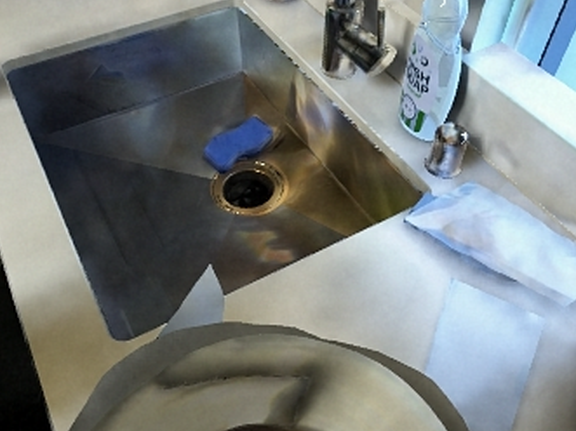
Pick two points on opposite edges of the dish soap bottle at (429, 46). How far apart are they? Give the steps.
Actual size ≈ 6.1 cm
Endpoints: (412, 42), (460, 53)
Size in the image = sqrt((460 - 412)^2 + (53 - 42)^2) = 49 px
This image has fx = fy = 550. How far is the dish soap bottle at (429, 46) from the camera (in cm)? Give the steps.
Depth = focal length * actual size / size in the image = 550 * 6.1 / 49 = 68.5 cm
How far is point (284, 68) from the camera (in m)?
0.945
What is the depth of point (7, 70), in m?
0.873
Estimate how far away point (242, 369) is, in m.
0.147
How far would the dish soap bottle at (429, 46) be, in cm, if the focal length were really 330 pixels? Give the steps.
Depth = focal length * actual size / size in the image = 330 * 6.1 / 49 = 41.1 cm
